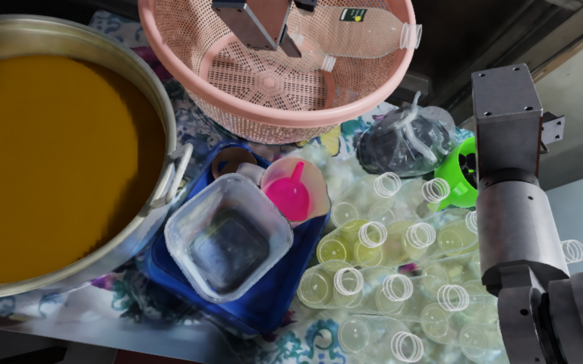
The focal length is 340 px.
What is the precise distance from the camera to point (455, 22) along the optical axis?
2.611 ft

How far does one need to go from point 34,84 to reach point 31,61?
1.45 inches

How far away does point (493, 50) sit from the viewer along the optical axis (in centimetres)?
77.2

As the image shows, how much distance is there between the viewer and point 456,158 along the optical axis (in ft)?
1.968

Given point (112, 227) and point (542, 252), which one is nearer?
point (542, 252)

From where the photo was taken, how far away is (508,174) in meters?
0.284

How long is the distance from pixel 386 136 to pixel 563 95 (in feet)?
1.576

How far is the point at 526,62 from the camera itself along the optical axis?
70.9cm

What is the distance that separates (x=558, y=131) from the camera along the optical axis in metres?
0.336

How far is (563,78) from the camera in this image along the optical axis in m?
0.724

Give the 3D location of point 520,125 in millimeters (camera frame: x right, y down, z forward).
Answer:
(177, -44, 263)

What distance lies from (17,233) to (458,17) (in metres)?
0.914

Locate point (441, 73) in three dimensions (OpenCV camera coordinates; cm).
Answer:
(42.0, -30.5, 95.3)

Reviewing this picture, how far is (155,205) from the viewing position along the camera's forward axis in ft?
1.191

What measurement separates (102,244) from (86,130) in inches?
6.07

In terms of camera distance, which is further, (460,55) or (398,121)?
(460,55)

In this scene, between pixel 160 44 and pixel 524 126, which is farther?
pixel 160 44
